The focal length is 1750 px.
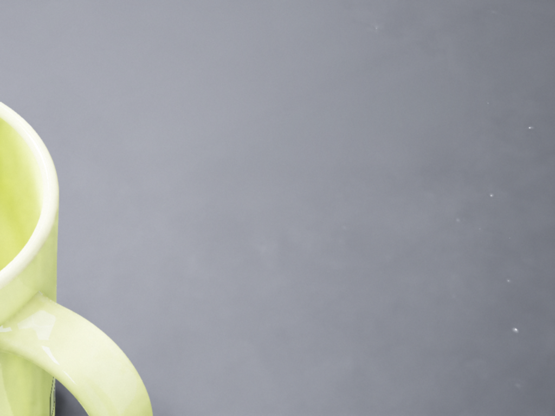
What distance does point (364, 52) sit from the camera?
628 millimetres

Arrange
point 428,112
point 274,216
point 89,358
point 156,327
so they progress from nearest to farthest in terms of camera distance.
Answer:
point 89,358, point 156,327, point 274,216, point 428,112

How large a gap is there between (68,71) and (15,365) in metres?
0.19

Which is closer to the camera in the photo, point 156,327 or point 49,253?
point 49,253

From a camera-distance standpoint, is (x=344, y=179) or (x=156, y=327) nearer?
(x=156, y=327)

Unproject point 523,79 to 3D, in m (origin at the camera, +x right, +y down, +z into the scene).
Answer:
(0.088, -0.046, 0.626)

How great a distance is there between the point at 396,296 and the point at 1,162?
14.6cm

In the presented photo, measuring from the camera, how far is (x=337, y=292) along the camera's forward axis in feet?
1.79

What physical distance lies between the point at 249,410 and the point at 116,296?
5.8 centimetres

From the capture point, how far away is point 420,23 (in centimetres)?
64.3

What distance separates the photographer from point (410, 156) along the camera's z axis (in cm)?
59.2

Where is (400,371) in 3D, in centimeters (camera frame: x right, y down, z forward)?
(3.7, 4.9, 52.6)

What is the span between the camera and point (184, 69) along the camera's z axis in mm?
613

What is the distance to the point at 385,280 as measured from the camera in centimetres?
55.1

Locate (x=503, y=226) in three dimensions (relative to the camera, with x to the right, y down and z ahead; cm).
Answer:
(7.4, 0.6, 57.3)

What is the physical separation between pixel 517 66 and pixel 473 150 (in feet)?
0.16

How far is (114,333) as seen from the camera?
0.53 m

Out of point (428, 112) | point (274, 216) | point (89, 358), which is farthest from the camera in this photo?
point (428, 112)

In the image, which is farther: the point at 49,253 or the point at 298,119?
the point at 298,119

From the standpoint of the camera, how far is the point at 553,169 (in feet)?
1.95

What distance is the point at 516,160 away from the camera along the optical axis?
0.60 metres

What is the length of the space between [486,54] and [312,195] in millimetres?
101

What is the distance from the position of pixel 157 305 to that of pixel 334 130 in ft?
0.33
